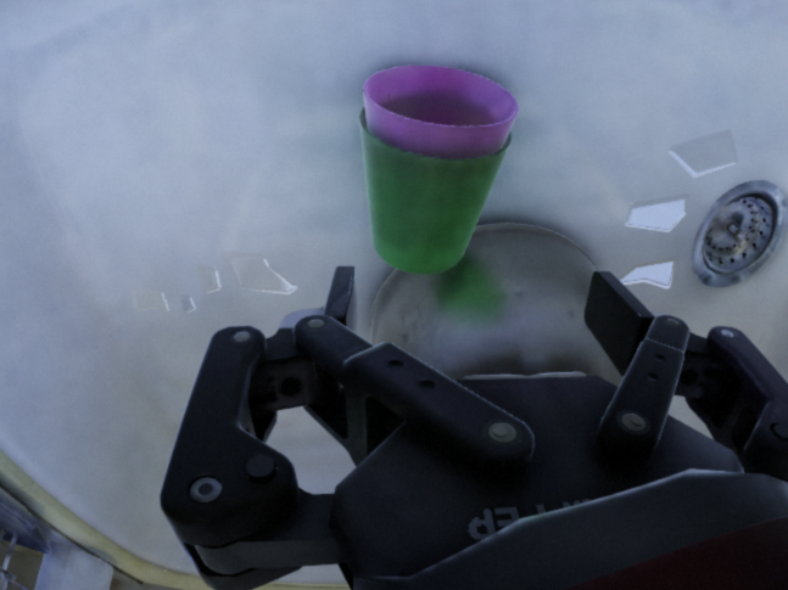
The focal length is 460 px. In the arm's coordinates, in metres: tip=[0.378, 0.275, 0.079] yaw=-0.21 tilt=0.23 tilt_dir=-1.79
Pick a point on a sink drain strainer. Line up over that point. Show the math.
Sink drain strainer: pixel (750, 240)
Going straight down, the gripper lands at: (454, 202)
Offset right in the image ≈ 0.305 m
Offset up in the image ≈ -0.064 m
Image right, in the arm's axes = (cos(yaw), sin(yaw)) = (cos(-0.21), sin(-0.21)) = (0.978, -0.208)
Image up, in the arm's axes = (-sin(yaw), cos(yaw)) = (0.208, 0.978)
Move = offset right × image right + offset up × image up = 0.305 × (0.978, -0.208) + (-0.064) × (0.208, 0.978) = (0.285, -0.126) m
Goal = tip + move = (0.378, 0.275) + (0.285, -0.126) = (0.663, 0.149) m
Distance to move = √(0.285² + (-0.126)²) = 0.312 m
Already lined up (within 0.02 m)? 0.312 ≥ 0.02, so no
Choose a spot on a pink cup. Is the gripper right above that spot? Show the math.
Pink cup: pixel (451, 130)
Going straight down, the gripper lands at: (454, 202)
Offset right in the image ≈ -0.005 m
Offset up in the image ≈ 0.040 m
Image right, in the arm's axes = (cos(yaw), sin(yaw)) = (cos(-0.21), sin(-0.21)) = (0.978, -0.208)
Image up, in the arm's axes = (-sin(yaw), cos(yaw)) = (0.208, 0.978)
Move = offset right × image right + offset up × image up = -0.005 × (0.978, -0.208) + 0.040 × (0.208, 0.978) = (0.003, 0.040) m
Goal = tip + move = (0.378, 0.275) + (0.003, 0.040) = (0.381, 0.315) m
Distance to move = √(0.003² + 0.040²) = 0.040 m
Lined up (within 0.02 m)? 0.040 ≥ 0.02, so no
